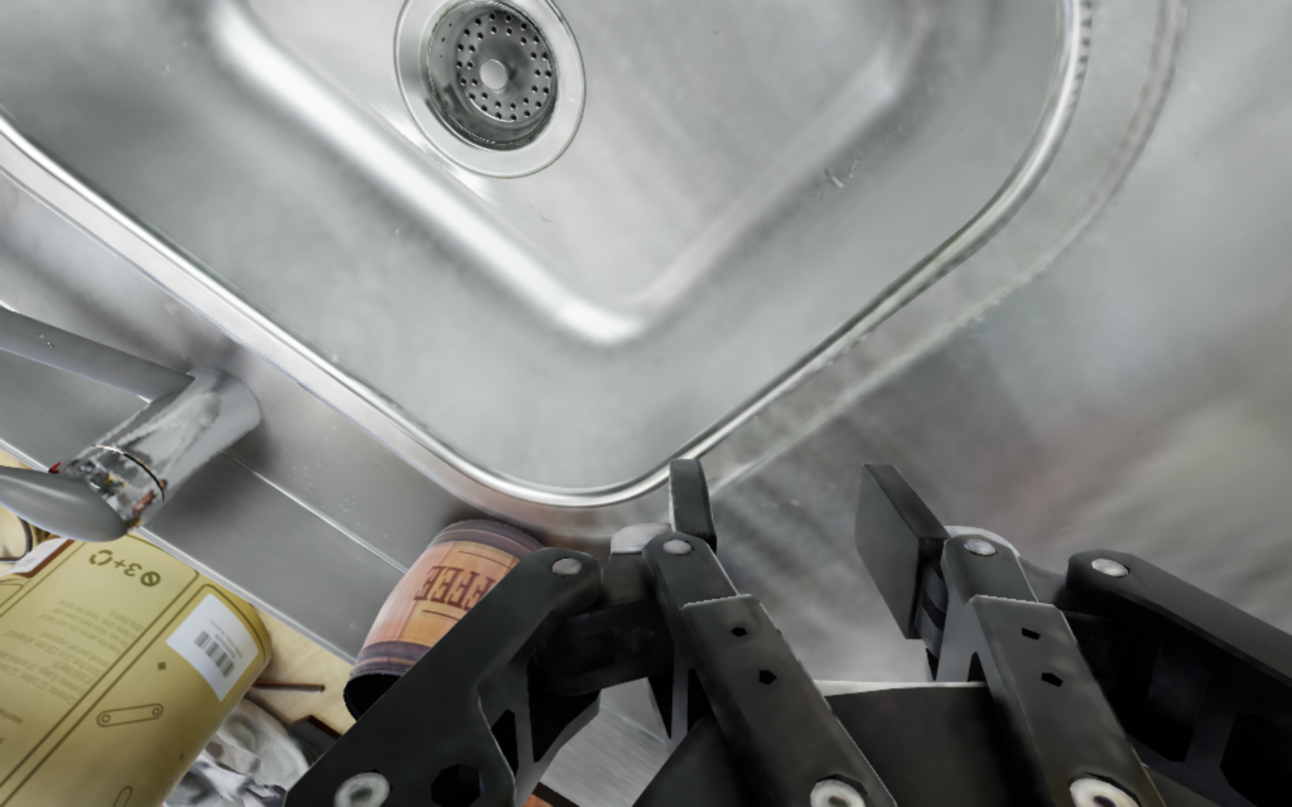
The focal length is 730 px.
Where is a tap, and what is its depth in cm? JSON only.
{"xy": [145, 473], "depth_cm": 34.8}
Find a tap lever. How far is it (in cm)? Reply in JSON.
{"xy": [41, 507], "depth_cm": 32.5}
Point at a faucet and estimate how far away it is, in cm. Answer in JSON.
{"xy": [59, 347], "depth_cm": 34.4}
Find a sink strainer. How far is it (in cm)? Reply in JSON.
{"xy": [487, 95], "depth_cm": 46.6}
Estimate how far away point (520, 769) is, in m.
0.102
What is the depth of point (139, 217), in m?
0.361
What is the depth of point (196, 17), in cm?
42.9
